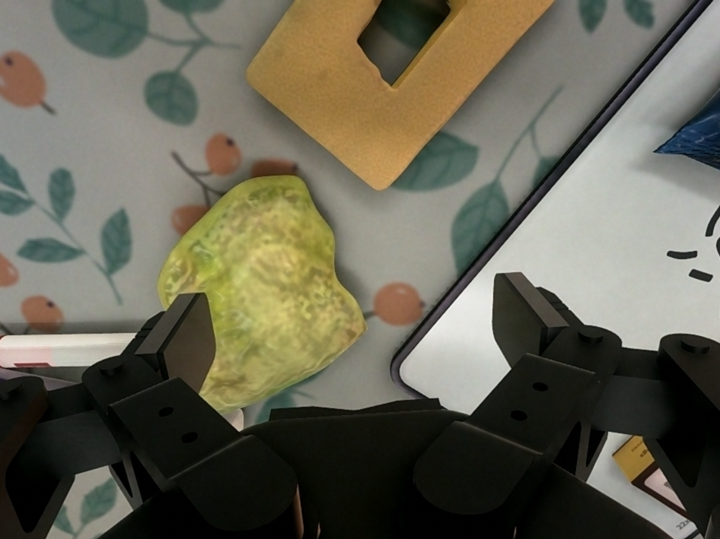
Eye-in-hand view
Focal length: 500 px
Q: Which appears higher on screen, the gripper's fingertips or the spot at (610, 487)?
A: the gripper's fingertips
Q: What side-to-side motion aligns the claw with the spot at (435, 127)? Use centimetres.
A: 3.2 right
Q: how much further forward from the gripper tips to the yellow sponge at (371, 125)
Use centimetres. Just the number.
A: 5.0
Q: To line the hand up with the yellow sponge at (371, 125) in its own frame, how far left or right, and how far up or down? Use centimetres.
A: 0.8 right; 4.9 up
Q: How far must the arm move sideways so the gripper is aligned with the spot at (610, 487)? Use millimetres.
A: 150 right
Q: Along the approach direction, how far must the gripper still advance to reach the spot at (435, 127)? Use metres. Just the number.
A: 0.050
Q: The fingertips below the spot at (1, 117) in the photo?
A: yes
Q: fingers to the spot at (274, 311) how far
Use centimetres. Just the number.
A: 6.4
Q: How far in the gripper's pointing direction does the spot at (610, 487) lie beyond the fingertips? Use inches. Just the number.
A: 3.1
